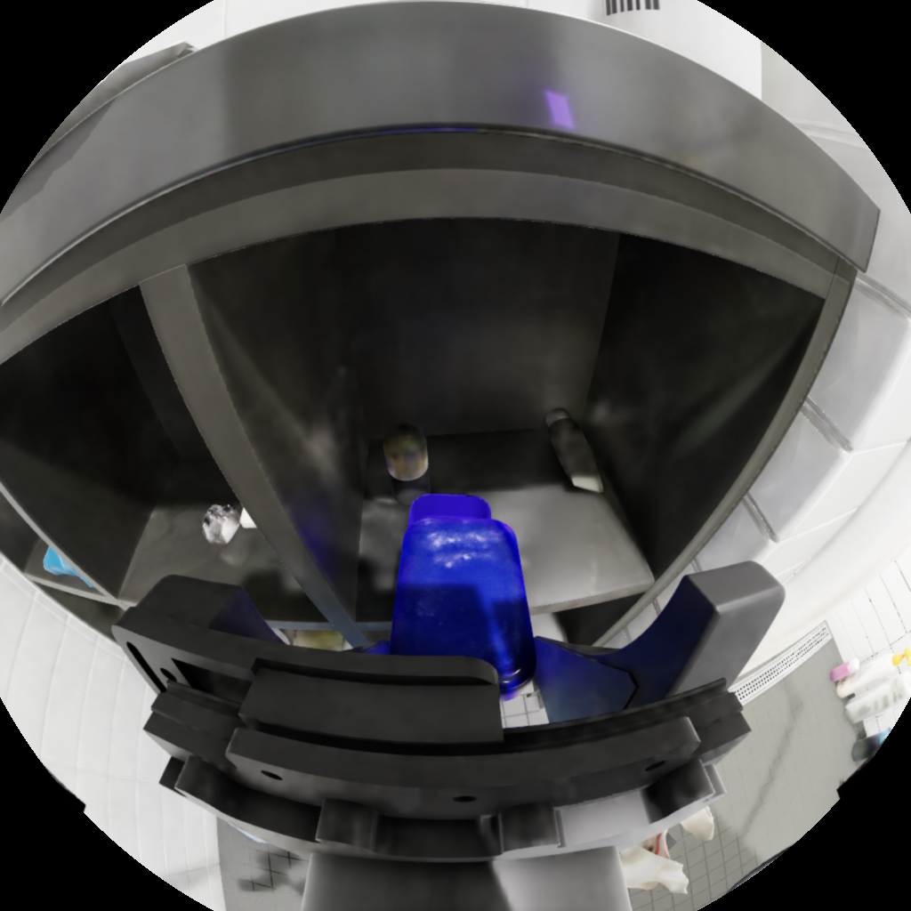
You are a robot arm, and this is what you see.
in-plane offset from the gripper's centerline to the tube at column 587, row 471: 0.122 metres to the right; 0.011 metres up.
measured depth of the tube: 0.312 metres.
